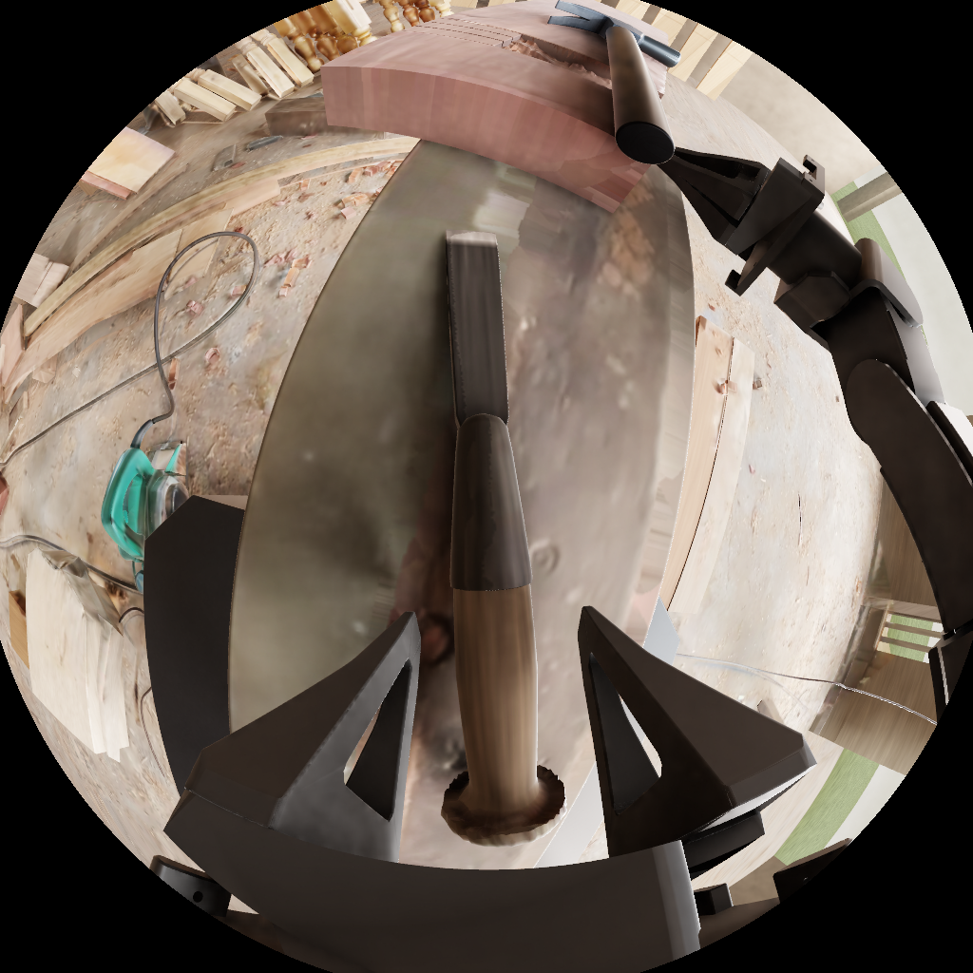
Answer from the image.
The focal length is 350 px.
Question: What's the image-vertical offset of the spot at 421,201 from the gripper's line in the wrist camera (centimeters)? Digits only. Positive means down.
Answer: -15.2

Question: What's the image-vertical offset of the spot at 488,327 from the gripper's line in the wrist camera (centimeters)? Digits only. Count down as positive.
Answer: -8.6

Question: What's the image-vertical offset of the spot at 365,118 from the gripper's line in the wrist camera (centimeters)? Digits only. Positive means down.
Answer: -22.5

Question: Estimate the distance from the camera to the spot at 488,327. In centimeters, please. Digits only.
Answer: 11.8

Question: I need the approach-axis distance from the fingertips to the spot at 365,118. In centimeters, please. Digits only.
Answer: 10.4

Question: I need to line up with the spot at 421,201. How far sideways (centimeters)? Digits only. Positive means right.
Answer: -3.5

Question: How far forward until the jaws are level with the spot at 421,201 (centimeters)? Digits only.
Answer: 8.8

